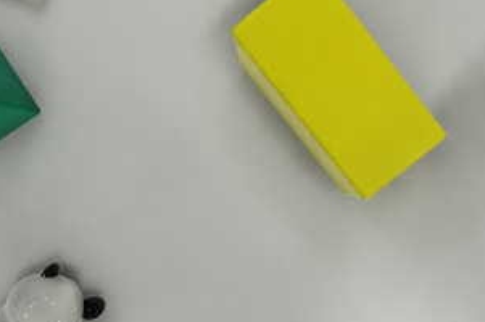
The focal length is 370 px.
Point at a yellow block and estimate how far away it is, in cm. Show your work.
Pixel: (318, 37)
Edge pixels: (266, 0), (402, 170)
Size in the image = √((402 − 266)² + (170 − 0)²) = 218 px
True size ≈ 5.8 cm
Depth = focal length × true size / size in the image = 370 × 5.8 / 218 = 9.8 cm
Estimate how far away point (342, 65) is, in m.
0.099
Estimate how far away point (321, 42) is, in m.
0.099
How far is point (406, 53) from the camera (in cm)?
12.7
